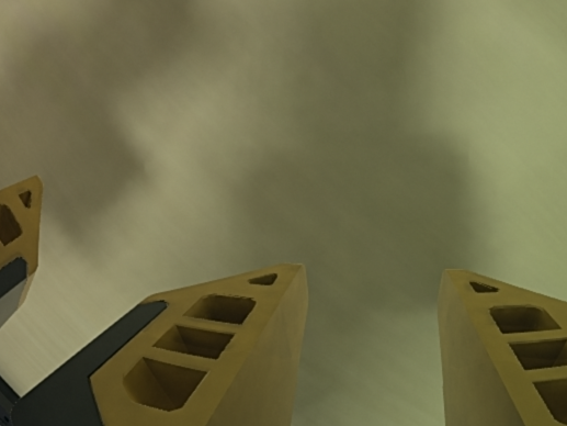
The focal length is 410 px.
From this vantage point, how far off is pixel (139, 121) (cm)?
Estimated at 17.2 centimetres.
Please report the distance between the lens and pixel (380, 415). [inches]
Looks like 7.7 inches.
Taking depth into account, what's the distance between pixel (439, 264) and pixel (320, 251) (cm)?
4.9 centimetres
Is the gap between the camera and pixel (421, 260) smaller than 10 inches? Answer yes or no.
yes
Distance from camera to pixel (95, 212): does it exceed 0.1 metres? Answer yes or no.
yes
